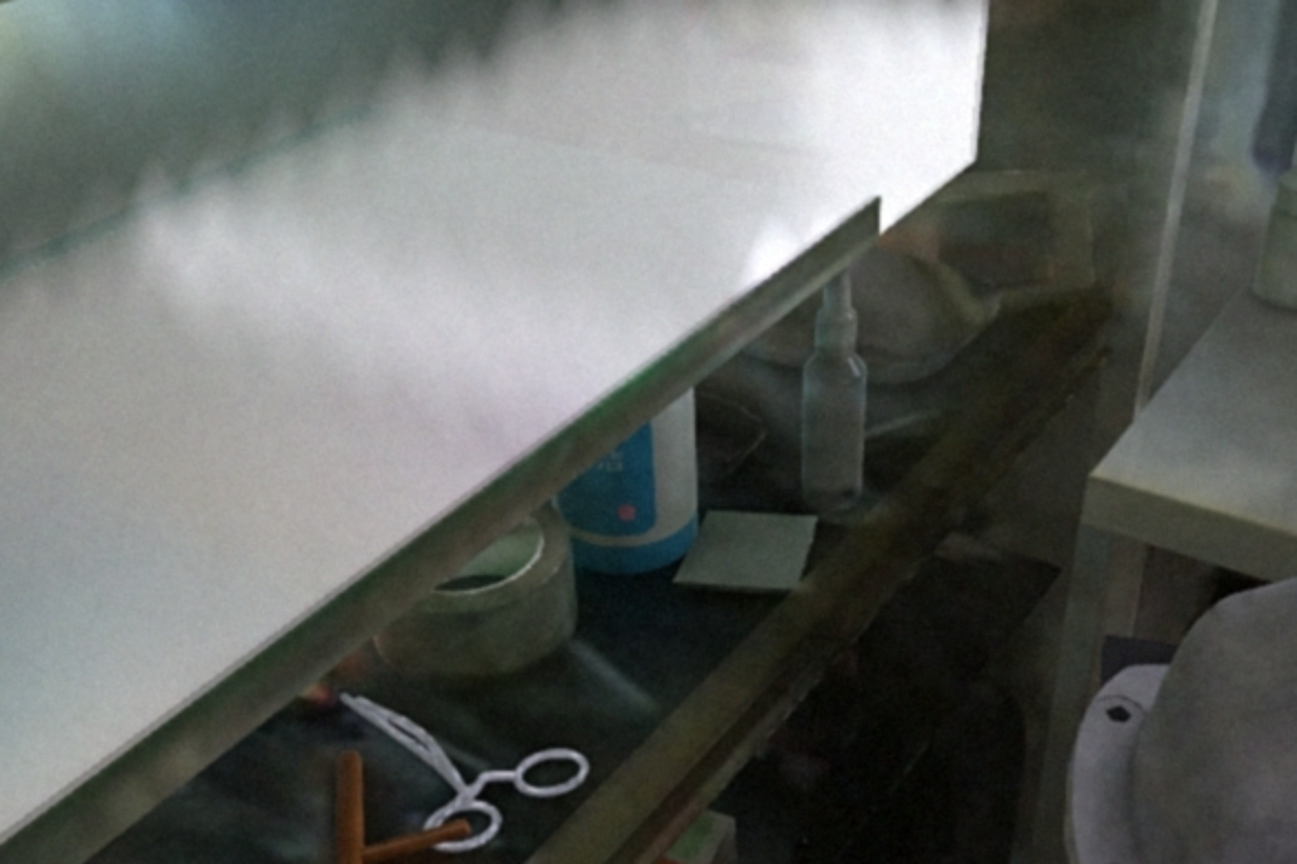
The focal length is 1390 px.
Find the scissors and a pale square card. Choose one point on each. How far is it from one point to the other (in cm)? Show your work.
Scissors: pixel (371, 711), depth: about 64.8 cm
Pale square card: pixel (725, 565), depth: about 71.5 cm
Difference across the image: about 18.6 cm
Depth difference = 71.5 - 64.8 = 6.7 cm
Total distance = sqrt(difference across the image^2 + depth difference^2) = sqrt(18.6^2 + 6.7^2) = 19.8 cm
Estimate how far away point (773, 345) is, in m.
0.880
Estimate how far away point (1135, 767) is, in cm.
46.4
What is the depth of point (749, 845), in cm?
83.7
